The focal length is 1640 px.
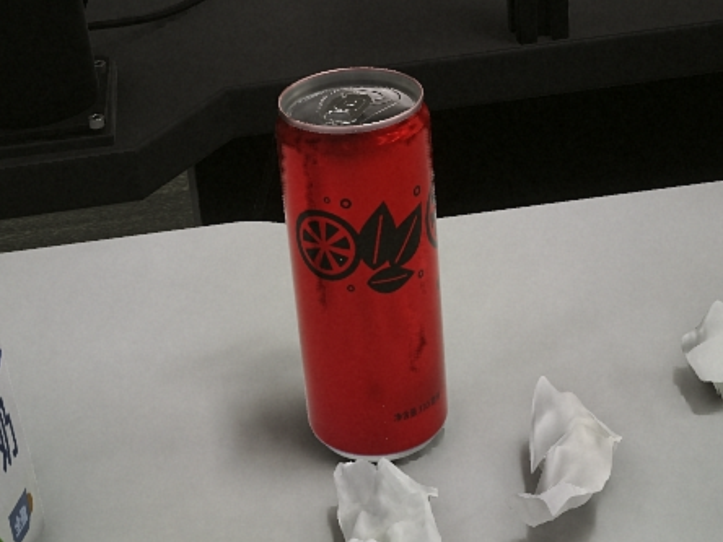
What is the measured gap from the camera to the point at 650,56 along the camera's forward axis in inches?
37.93

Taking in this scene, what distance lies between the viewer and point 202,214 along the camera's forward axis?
123.2 centimetres

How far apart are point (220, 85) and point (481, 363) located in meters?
0.305

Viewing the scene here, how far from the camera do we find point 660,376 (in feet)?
2.246

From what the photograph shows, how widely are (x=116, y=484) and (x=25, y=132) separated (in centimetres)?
28.5

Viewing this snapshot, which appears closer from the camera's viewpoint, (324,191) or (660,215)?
(324,191)

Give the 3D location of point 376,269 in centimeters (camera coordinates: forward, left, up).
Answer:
(60.0, -0.6, 0.1)

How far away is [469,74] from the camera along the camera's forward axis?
3.121ft

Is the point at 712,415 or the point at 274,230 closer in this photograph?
the point at 712,415

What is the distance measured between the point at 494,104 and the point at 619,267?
0.352m

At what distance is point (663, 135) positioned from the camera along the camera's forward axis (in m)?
1.125

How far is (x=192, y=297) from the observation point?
0.772 m

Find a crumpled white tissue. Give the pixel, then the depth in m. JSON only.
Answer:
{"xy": [575, 440], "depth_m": 0.603}

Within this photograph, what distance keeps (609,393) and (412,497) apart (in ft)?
0.414

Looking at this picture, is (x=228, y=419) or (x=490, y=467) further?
(x=228, y=419)

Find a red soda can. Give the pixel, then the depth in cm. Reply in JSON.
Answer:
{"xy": [383, 323], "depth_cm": 61.1}

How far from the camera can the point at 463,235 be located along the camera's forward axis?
803mm

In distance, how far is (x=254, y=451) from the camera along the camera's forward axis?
0.661 metres

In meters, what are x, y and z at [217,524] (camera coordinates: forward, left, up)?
(0.622, 0.055, -0.096)
